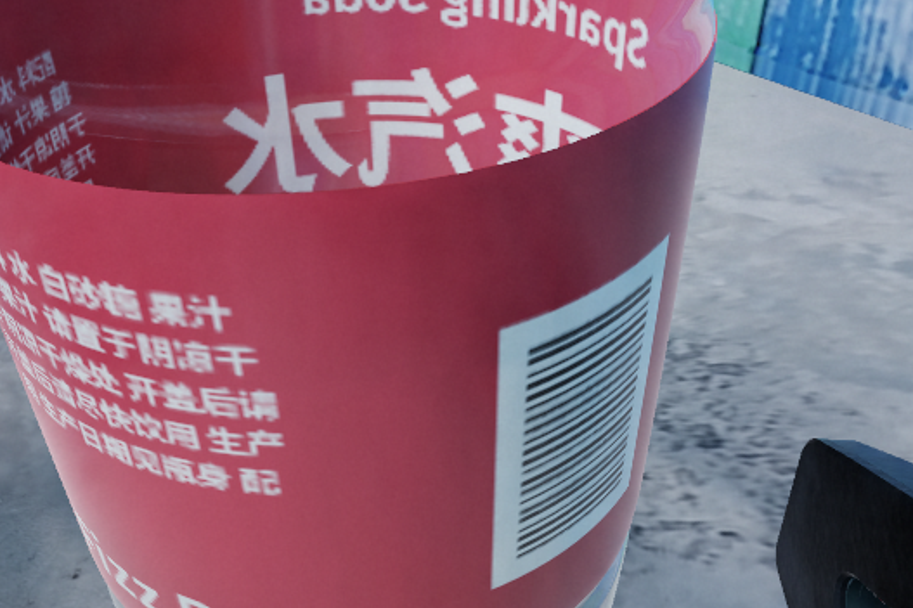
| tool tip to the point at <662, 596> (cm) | 16 |
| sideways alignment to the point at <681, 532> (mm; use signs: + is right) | 81 |
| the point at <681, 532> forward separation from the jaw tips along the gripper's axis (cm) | 12 |
